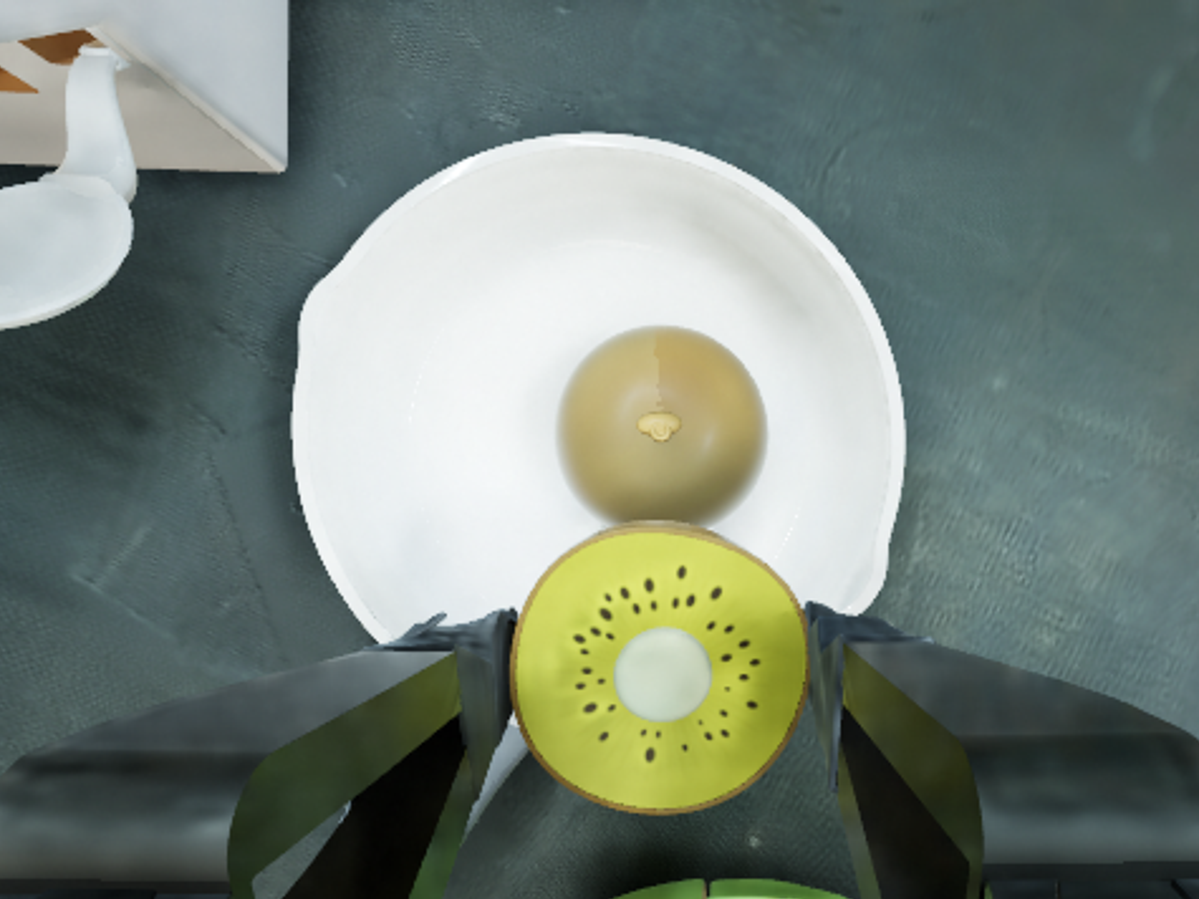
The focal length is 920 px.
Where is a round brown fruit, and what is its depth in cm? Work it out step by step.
Pixel: (677, 397)
Edge pixels: (555, 423), (769, 428)
Size in the image = √((769 - 555)² + (428 - 423)²) = 214 px
Physical size ≈ 4.3 cm
Distance = focal length · physical size / size in the image = 920 · 4.3 / 214 = 18.5 cm
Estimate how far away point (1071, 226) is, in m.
0.212
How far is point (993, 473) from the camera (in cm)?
21.3
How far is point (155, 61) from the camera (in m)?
0.150
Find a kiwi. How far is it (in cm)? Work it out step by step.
Pixel: (670, 678)
Edge pixels: (510, 667), (809, 667)
Size in the image = 809 - 510 = 299 px
Physical size ≈ 4.5 cm
Distance = focal length · physical size / size in the image = 920 · 4.5 / 299 = 13.8 cm
